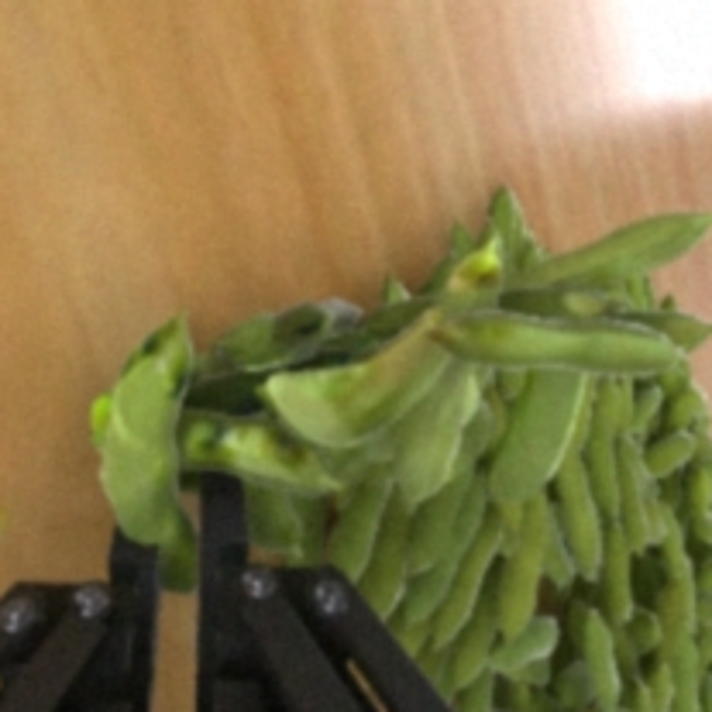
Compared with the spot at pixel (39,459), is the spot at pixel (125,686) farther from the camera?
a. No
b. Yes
a. No
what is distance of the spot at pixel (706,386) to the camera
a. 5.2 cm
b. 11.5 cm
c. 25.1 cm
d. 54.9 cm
d. 54.9 cm
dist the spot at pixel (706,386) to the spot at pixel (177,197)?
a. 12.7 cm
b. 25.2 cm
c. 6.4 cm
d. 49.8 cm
d. 49.8 cm
